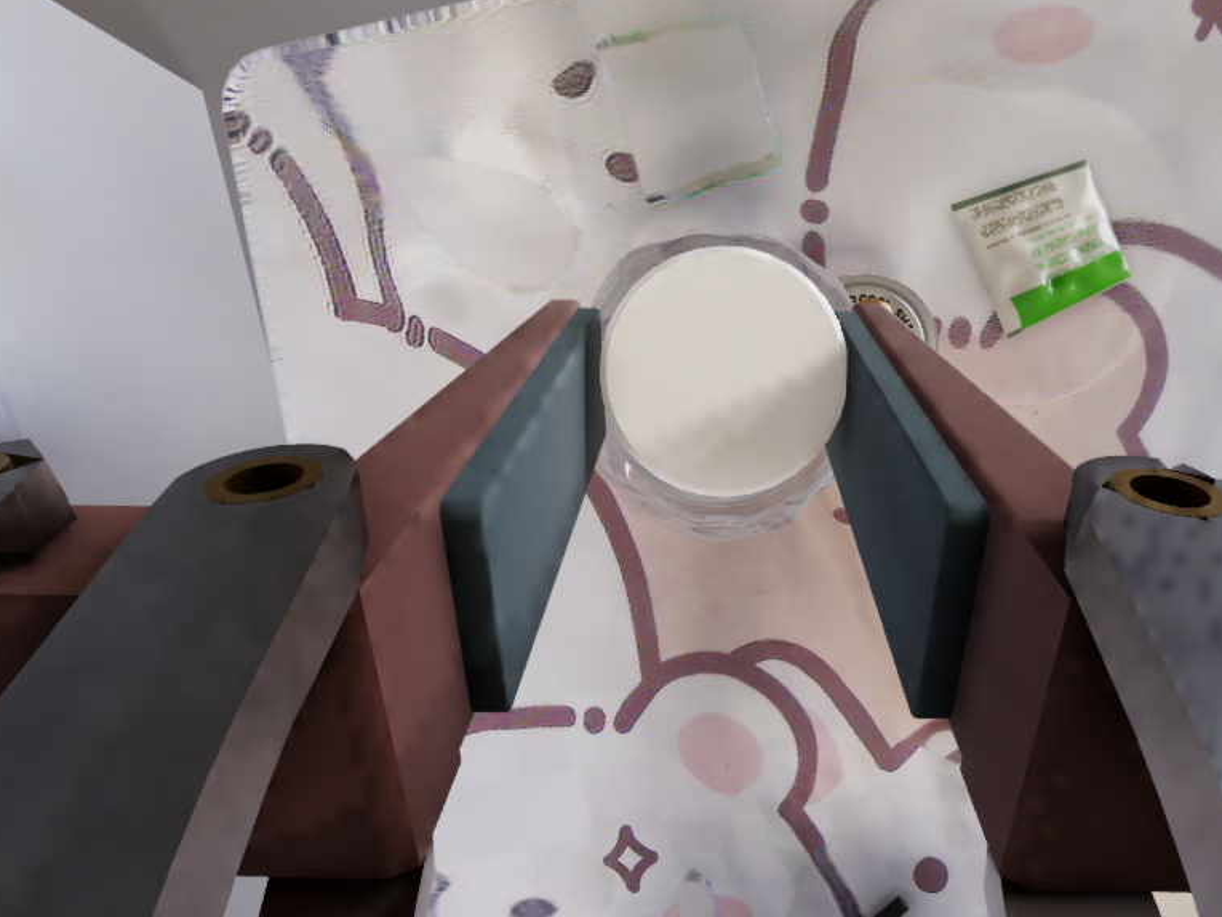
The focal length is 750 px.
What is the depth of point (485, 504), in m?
0.053
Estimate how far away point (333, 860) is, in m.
0.049
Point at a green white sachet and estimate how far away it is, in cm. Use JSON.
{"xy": [1056, 226], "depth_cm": 37.4}
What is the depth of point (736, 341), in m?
0.092
